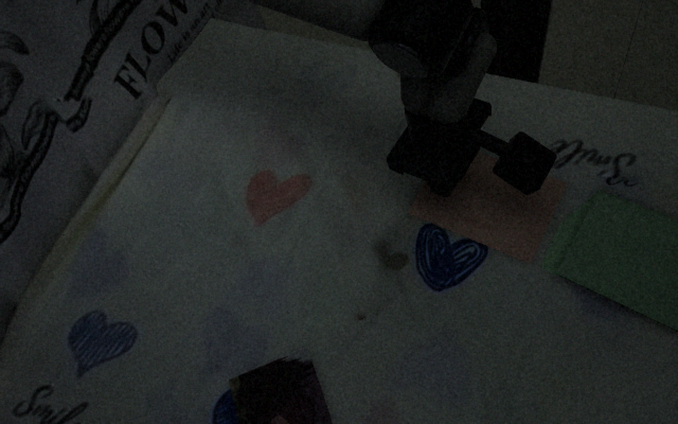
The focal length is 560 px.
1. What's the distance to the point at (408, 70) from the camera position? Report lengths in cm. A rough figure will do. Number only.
42
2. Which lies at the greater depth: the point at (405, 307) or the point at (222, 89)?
point at (222, 89)
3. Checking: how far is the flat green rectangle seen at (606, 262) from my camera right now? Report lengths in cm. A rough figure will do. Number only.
55
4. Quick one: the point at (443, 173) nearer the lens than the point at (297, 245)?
yes
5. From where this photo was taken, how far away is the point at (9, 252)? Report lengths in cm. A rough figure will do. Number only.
60
